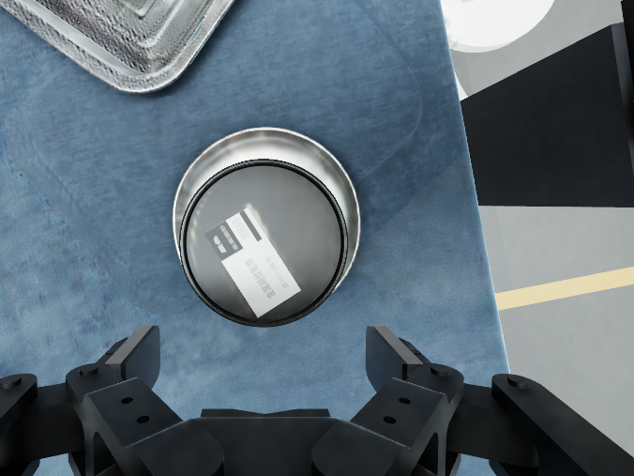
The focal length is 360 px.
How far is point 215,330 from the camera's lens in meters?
0.27

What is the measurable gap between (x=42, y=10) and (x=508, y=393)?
1.097ft

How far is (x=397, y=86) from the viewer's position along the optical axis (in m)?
0.28

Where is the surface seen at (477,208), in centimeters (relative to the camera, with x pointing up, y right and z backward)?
(2.3, 11.9, -29.7)

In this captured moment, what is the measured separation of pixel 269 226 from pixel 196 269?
0.136ft

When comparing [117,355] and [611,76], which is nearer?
[117,355]

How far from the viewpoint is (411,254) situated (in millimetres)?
290

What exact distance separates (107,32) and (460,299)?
33.3 centimetres

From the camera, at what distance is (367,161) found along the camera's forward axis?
27.7cm

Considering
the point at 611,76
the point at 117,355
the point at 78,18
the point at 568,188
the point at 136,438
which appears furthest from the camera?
the point at 568,188

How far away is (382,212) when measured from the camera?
0.929ft

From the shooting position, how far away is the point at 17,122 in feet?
0.75

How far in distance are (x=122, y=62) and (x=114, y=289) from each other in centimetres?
17.0

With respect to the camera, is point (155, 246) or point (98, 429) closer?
point (98, 429)

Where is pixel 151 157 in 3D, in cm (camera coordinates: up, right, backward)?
(6.1, -12.6, -24.9)

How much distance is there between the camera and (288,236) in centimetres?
17.4

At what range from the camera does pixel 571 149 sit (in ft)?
1.18
